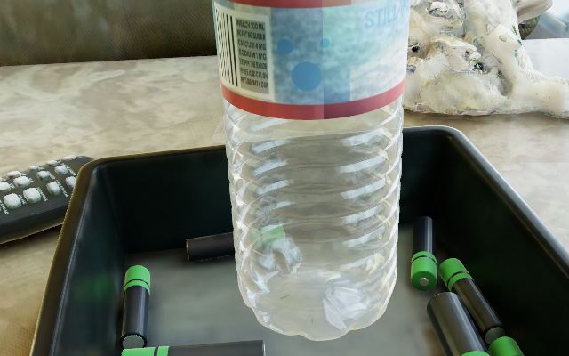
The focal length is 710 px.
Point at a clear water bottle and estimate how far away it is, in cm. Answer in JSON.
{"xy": [306, 137], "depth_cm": 22.2}
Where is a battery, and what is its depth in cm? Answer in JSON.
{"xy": [137, 306], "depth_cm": 27.4}
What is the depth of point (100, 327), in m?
0.257
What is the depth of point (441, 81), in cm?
45.0
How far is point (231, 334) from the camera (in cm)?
27.2
